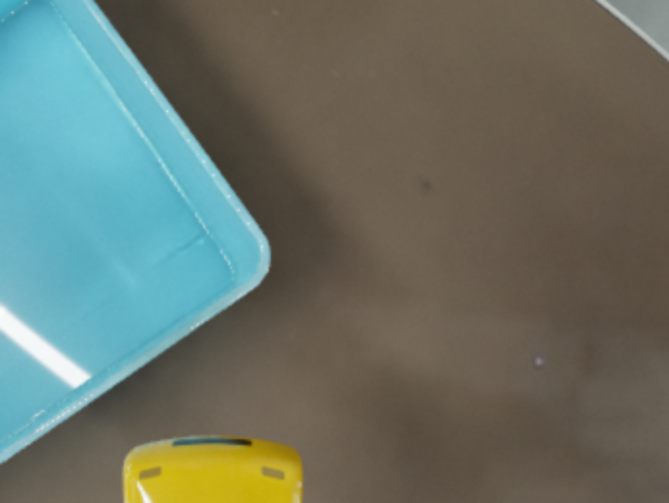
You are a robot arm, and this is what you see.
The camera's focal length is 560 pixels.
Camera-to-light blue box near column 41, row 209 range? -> 10.8 inches
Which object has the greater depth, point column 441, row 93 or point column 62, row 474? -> point column 441, row 93
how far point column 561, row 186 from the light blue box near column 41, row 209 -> 12.0 inches
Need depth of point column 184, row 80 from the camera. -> 11.8 inches
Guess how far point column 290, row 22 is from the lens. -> 12.3 inches
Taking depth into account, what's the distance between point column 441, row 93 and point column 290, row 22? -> 3.8 inches
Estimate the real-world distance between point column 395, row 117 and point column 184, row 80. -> 4.8 inches
